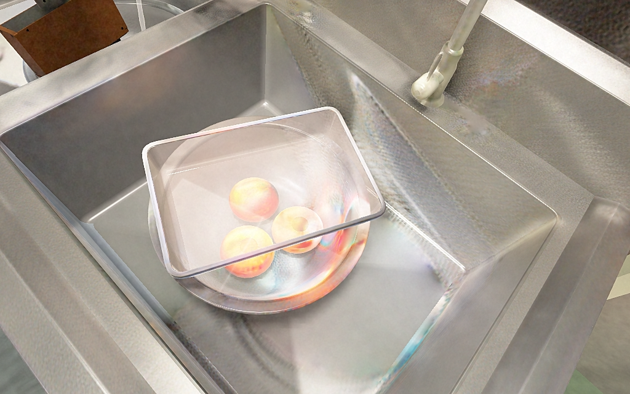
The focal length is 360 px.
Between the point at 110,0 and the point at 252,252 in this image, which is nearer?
the point at 252,252

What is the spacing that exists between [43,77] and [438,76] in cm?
48.2

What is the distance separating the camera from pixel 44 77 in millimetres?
440

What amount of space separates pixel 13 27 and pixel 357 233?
55.7cm

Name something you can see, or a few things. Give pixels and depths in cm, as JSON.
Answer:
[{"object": "clear plastic box", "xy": [306, 182], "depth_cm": 55.4}]

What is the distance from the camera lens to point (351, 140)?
0.53 m

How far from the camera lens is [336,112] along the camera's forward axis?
55.3 cm

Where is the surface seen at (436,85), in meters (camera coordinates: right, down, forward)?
(0.150, -0.137, 0.449)

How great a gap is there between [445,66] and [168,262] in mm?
404

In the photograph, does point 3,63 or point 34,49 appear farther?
point 3,63

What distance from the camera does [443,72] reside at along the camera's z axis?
45.2cm

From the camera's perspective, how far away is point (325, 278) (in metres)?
0.49

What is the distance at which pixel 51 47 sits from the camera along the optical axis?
21.12 inches

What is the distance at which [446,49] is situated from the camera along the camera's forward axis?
0.43m

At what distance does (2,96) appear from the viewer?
16.49 inches

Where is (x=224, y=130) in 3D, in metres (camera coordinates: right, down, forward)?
(-0.126, -0.093, 0.510)

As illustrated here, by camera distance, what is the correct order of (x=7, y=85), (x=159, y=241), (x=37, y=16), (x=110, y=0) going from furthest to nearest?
(x=7, y=85) → (x=110, y=0) → (x=37, y=16) → (x=159, y=241)
